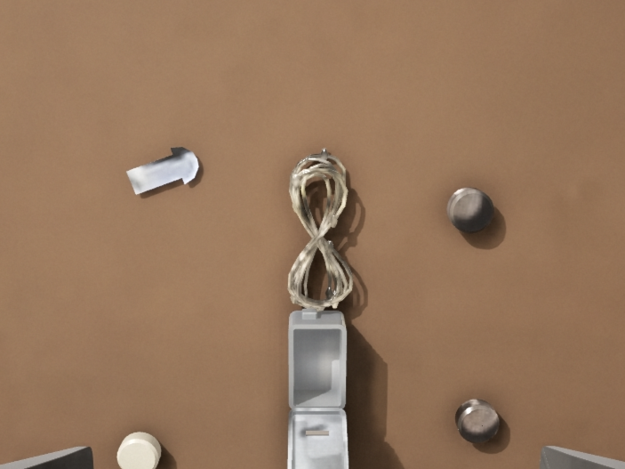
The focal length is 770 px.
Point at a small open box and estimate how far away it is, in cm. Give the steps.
Pixel: (310, 440)
Edge pixels: (288, 322), (344, 322)
Span in pixels = 344 − 288 = 56 px
Real span ≈ 1.5 cm
Depth = focal length × real span / span in pixels = 770 × 1.5 / 56 = 20.6 cm
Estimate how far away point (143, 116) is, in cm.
19.7
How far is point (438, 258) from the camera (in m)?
0.207
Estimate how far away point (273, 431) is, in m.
0.218
